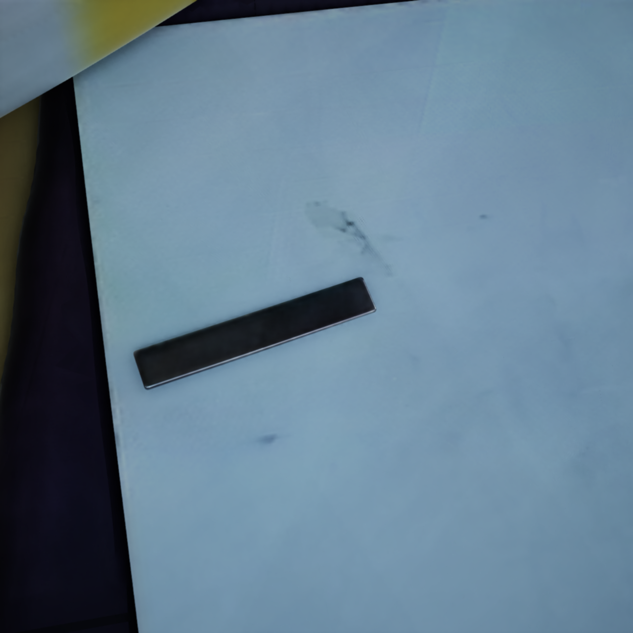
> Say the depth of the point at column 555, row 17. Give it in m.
0.247 m
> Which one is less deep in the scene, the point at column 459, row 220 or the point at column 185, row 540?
the point at column 185, row 540
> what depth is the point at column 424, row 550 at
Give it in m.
0.191 m
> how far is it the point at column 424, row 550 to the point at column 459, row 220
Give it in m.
0.083 m
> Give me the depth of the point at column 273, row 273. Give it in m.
0.211 m
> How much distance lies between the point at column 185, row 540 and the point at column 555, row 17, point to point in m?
0.175 m
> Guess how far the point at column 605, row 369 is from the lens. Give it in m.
0.210 m
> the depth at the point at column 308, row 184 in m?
0.221 m
